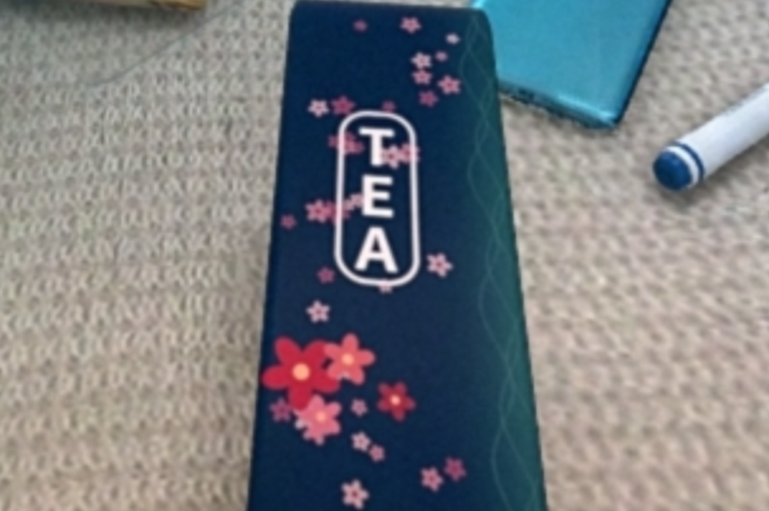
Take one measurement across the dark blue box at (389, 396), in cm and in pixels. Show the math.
Real size ≈ 5.3 cm
Endpoints: (255, 403), (533, 389)
Size in the image = √((533 - 255)² + (403 - 389)²) = 278 px
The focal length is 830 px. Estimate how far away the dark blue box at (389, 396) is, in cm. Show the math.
Distance = focal length × real size / size in the image = 830 × 5.3 / 278 = 15.8 cm
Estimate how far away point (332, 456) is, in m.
0.150
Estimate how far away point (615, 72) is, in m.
0.294
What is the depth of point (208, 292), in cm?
25.8
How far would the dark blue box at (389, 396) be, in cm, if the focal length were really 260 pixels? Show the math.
Distance = focal length × real size / size in the image = 260 × 5.3 / 278 = 5.0 cm
